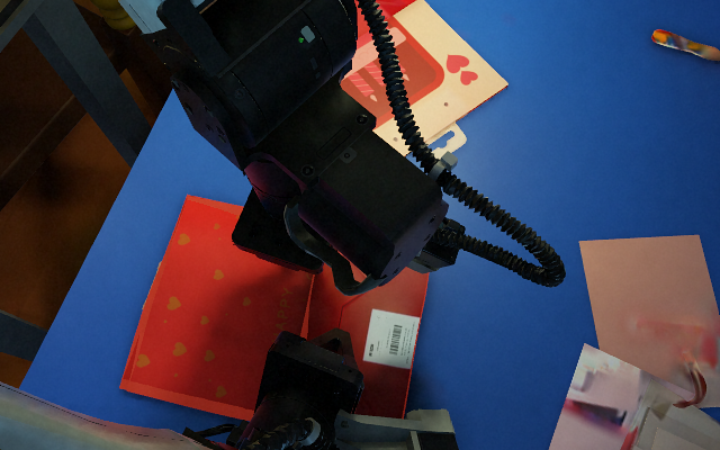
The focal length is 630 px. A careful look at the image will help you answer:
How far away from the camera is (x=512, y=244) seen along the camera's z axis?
1.872ft

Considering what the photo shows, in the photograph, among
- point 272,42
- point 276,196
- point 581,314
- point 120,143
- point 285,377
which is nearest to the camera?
point 272,42

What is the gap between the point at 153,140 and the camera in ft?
1.99

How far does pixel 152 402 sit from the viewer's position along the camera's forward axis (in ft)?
1.71

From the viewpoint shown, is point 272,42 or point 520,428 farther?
point 520,428

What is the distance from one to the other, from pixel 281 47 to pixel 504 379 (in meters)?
0.37

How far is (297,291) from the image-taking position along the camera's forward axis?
1.789 ft

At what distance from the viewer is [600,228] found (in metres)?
0.58

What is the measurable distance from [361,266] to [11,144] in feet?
2.45

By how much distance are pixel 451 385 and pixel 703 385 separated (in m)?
0.21

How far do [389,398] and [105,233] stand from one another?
11.65 inches

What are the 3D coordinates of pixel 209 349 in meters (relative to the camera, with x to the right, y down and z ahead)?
(-0.127, 0.105, 0.533)

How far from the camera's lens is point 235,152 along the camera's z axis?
28.9 cm

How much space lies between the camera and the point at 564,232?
57.5cm

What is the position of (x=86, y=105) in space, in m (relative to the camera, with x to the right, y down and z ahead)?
(-0.338, -0.148, 0.776)

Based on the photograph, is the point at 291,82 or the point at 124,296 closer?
the point at 291,82

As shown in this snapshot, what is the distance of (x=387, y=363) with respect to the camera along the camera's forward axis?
0.52 meters

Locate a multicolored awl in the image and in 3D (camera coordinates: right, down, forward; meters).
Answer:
[659, 34], at (0.303, -0.193, 0.636)
